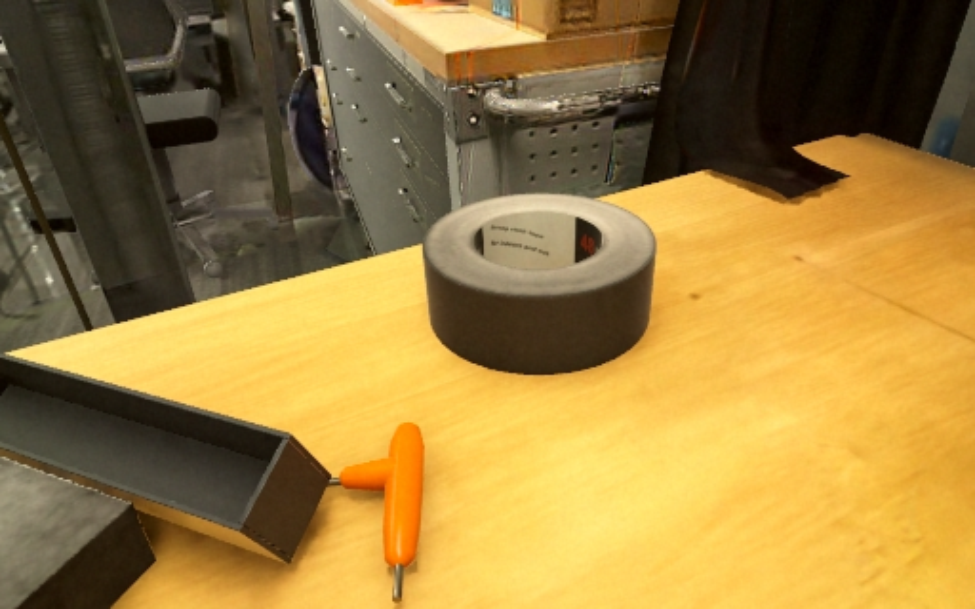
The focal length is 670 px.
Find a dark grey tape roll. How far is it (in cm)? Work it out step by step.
Pixel: (587, 278)
Opposite edges: (426, 284), (653, 284)
Size in pixels = 653 - 426 = 227 px
Real size ≈ 11.6 cm
Distance from the camera = focal length × real size / size in pixels = 670 × 11.6 / 227 = 34.2 cm
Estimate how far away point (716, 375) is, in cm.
32.9
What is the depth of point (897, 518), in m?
0.252
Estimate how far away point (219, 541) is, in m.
0.257
